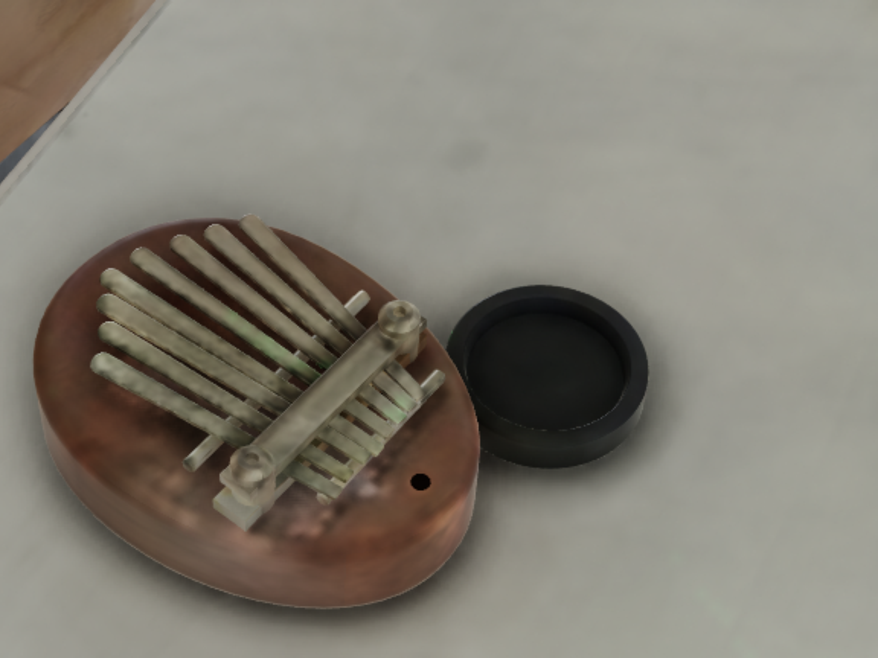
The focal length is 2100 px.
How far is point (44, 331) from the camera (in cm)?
31.5
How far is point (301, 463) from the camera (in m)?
0.294
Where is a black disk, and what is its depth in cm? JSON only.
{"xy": [508, 349], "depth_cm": 32.9}
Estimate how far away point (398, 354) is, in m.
0.305
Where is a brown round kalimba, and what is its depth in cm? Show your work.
Position in the image: (264, 376)
Edge pixels: (45, 307), (470, 520)
Apparent size = √((470 - 45)² + (520 - 307)²) = 475 px
Real size ≈ 7.2 cm
Distance from the camera = focal length · real size / apparent size = 2100 · 7.2 / 475 = 31.8 cm
